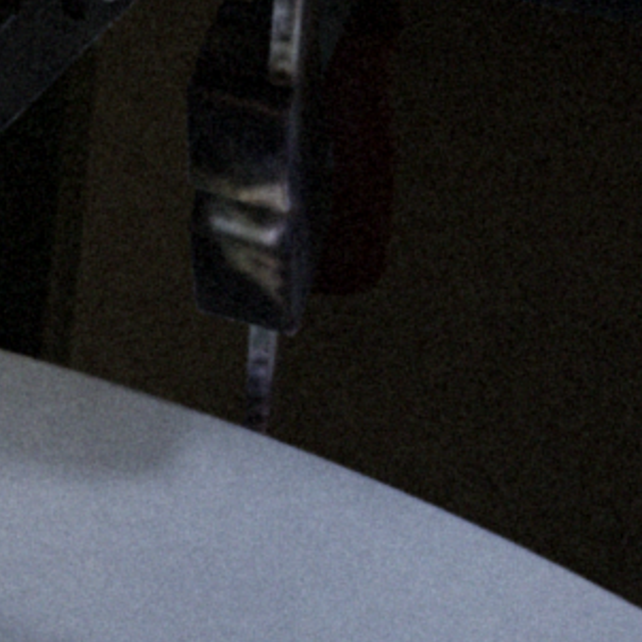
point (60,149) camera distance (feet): 4
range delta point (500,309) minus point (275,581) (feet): 4
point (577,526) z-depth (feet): 7
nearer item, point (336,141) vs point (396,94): point (336,141)
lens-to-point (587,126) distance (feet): 7
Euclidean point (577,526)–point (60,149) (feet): 3
